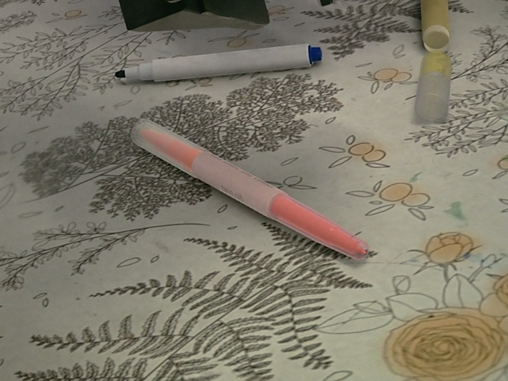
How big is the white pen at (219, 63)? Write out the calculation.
True size ≈ 8.9 cm
Edge pixels: (114, 74), (321, 53)
Apparent size = √((321 − 114)² + (74 − 53)²) = 208 px
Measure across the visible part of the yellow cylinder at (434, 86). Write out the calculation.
True size ≈ 1.3 cm
Edge pixels: (417, 85), (449, 88)
Apparent size = √((449 − 417)² + (88 − 85)²) = 32 px
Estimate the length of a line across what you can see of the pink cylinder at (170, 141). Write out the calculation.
True size ≈ 1.1 cm
Edge pixels: (161, 158), (175, 133)
Apparent size = √((175 − 161)² + (158 − 133)²) = 29 px
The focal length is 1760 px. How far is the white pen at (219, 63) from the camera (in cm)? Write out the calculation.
Distance = focal length × true size / apparent size = 1760 × 8.9 / 208 = 75.3 cm
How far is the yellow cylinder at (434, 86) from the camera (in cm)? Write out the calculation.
Distance = focal length × true size / apparent size = 1760 × 1.3 / 32 = 71.5 cm
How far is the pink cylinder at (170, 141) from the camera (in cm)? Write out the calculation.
Distance = focal length × true size / apparent size = 1760 × 1.1 / 29 = 66.8 cm
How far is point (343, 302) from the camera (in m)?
0.58
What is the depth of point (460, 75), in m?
0.71
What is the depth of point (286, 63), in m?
0.73
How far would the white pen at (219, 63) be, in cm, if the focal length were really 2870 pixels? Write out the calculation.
Distance = focal length × true size / apparent size = 2870 × 8.9 / 208 = 122.8 cm
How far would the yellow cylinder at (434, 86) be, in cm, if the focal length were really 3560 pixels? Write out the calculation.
Distance = focal length × true size / apparent size = 3560 × 1.3 / 32 = 144.6 cm
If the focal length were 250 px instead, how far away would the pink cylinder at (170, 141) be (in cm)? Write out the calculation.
Distance = focal length × true size / apparent size = 250 × 1.1 / 29 = 9.5 cm
